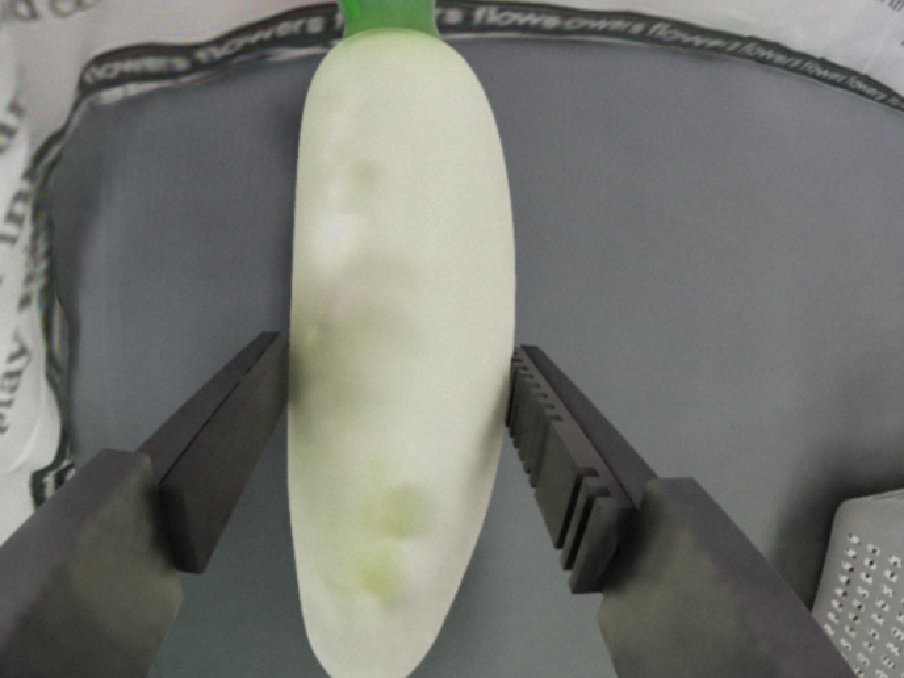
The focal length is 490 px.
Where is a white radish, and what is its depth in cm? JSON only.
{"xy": [363, 417], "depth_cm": 7.7}
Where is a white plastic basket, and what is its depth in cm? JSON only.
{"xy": [903, 535], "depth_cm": 11.6}
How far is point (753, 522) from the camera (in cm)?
17.2
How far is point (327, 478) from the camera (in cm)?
8.1
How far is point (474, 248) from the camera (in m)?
0.08
